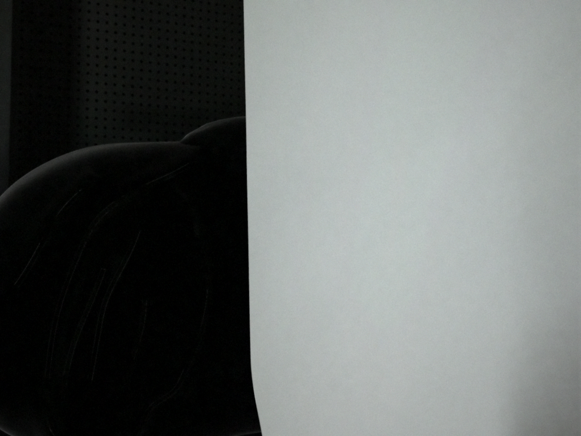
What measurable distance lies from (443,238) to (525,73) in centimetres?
8.2

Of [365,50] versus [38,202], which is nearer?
[365,50]

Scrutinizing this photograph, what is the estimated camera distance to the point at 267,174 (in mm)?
503

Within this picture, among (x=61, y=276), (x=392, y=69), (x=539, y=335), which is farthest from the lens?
(x=61, y=276)

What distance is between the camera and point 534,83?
0.261 metres

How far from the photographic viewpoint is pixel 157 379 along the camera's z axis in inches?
22.48

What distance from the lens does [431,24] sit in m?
0.322

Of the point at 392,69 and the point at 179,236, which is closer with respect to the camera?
the point at 392,69

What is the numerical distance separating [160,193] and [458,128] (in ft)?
1.049

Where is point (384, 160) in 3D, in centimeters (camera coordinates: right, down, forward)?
(4.9, -3.0, 35.7)

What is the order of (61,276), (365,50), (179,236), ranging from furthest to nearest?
(179,236), (61,276), (365,50)

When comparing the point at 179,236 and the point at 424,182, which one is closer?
the point at 424,182

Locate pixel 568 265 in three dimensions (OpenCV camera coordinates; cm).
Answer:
(9.9, 1.7, 24.4)

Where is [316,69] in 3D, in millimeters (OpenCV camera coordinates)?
(16, -93, 433)

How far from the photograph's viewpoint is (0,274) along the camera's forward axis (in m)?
0.534

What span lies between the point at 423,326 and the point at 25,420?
371mm

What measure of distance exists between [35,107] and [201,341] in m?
0.348

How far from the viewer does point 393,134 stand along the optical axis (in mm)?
350

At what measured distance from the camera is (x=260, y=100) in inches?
20.43

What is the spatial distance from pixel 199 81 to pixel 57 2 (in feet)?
0.589

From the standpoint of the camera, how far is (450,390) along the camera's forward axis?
303 millimetres

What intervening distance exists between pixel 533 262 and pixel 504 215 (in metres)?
0.024

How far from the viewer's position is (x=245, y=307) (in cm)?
60.1
